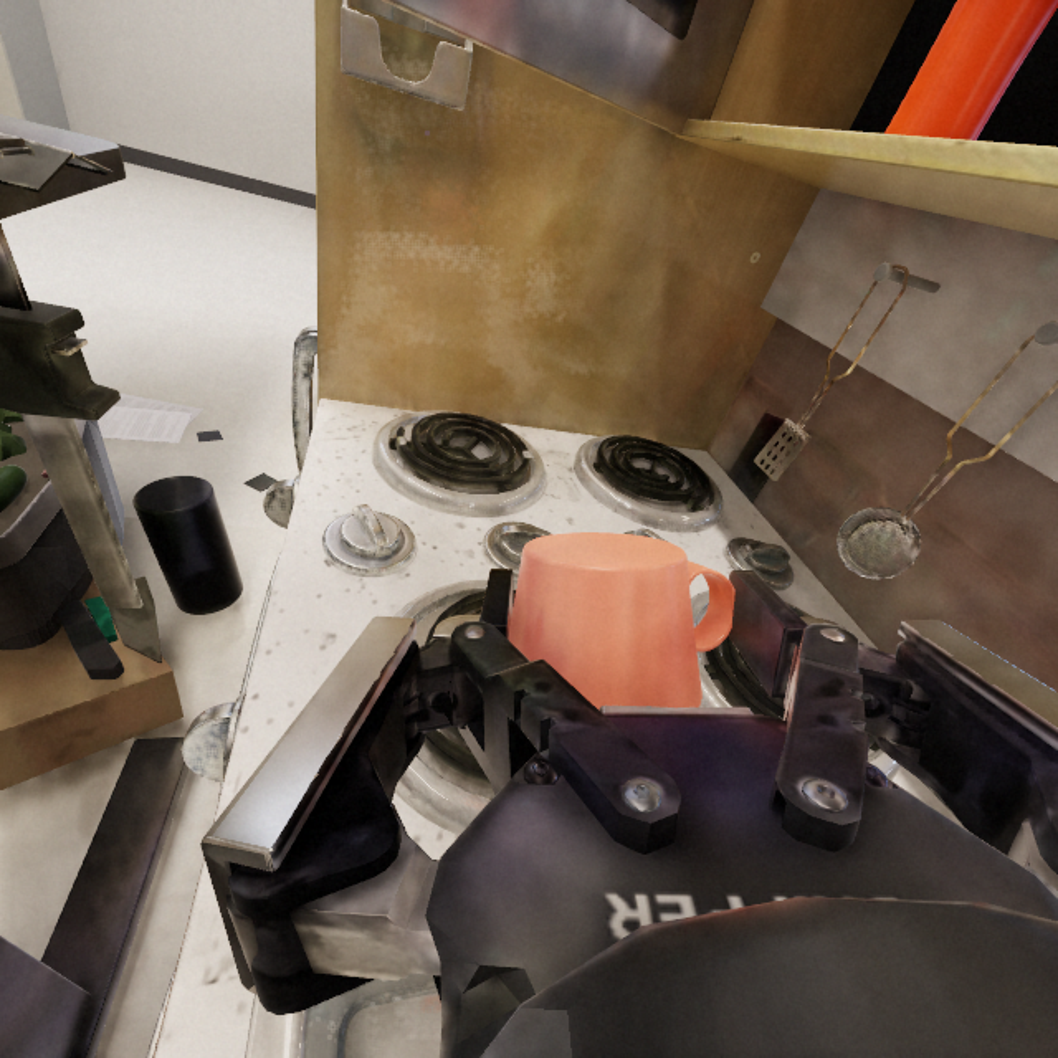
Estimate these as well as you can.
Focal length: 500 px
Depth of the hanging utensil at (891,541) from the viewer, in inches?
11.3in
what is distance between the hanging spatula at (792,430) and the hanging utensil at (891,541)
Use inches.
4.1in
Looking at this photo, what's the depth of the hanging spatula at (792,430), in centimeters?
35.6cm
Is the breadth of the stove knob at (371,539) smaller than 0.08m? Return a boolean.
true
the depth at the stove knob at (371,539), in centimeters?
28.3cm
